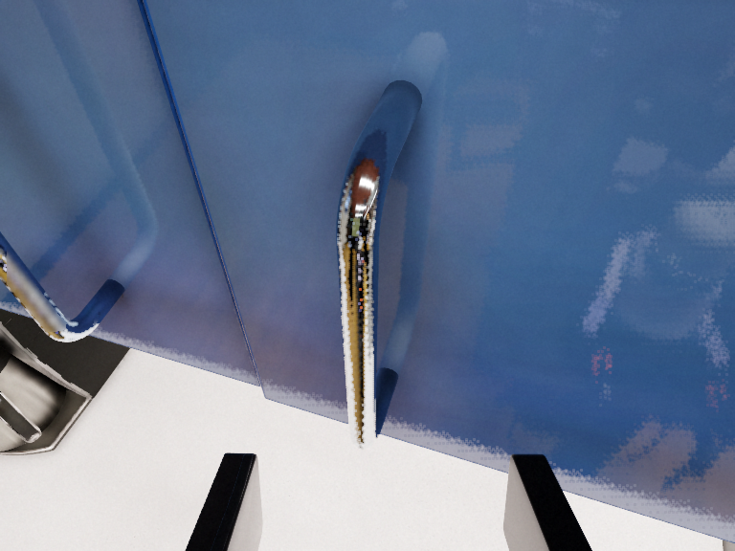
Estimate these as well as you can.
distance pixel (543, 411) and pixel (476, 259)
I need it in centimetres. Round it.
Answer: About 7 centimetres
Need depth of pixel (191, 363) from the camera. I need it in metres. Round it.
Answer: About 0.23 metres
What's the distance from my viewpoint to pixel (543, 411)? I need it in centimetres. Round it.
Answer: About 16 centimetres
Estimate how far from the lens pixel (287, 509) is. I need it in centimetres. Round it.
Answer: About 74 centimetres
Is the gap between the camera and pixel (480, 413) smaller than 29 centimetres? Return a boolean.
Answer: True
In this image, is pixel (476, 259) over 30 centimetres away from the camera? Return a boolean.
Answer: False
